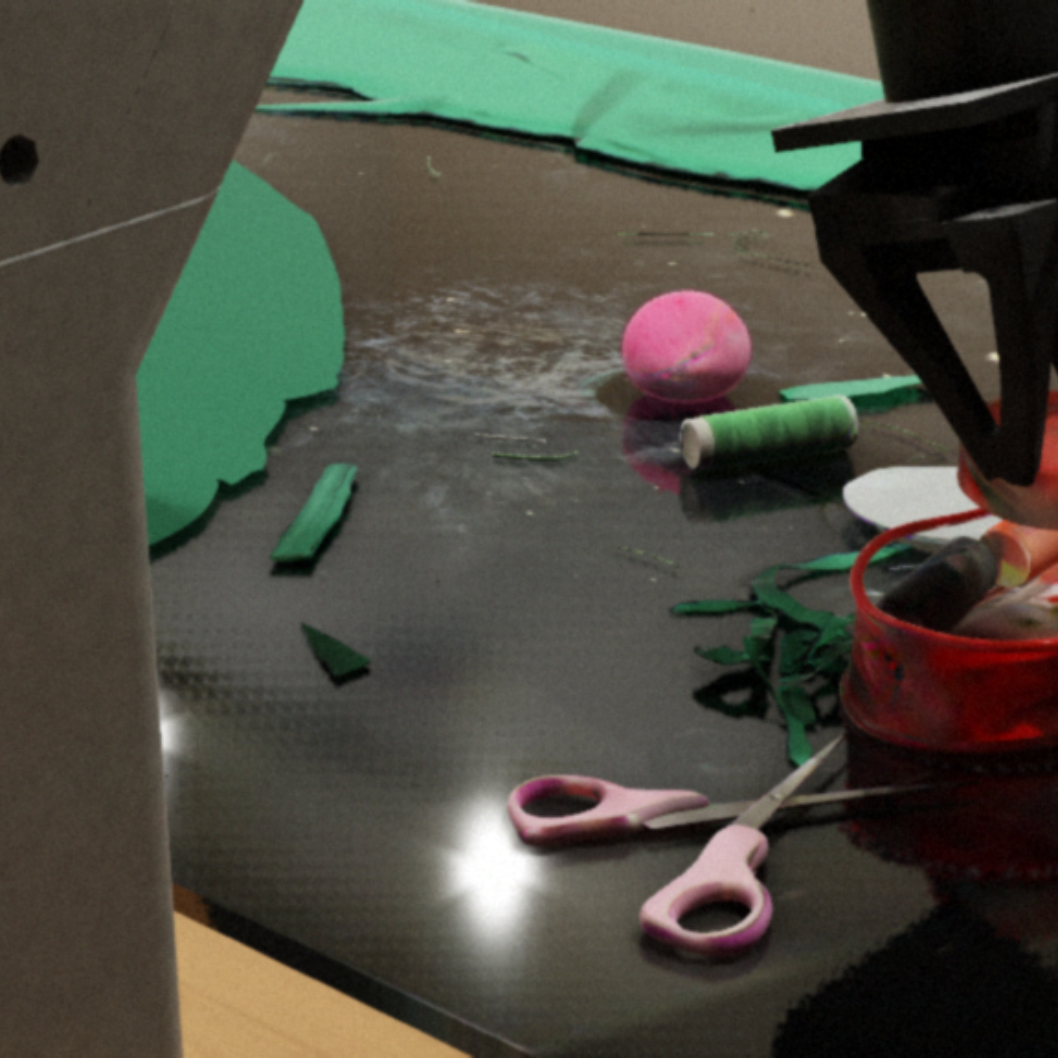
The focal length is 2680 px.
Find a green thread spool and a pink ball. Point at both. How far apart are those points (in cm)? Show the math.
Green thread spool: pixel (838, 427), depth ≈ 86.0 cm
Pink ball: pixel (686, 362), depth ≈ 88.3 cm
Difference across the image ≈ 5.4 cm
Depth difference = 88.3 - 86.0 = 2.3 cm
Distance = √(difference across the image² + depth difference²) = √(5.4² + 2.3²) = 5.9 cm
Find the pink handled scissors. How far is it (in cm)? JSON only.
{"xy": [700, 886], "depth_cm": 62.3}
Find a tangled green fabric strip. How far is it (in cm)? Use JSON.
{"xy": [831, 629], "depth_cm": 73.6}
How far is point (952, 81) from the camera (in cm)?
66.5
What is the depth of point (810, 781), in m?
0.680
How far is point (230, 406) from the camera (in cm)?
87.6
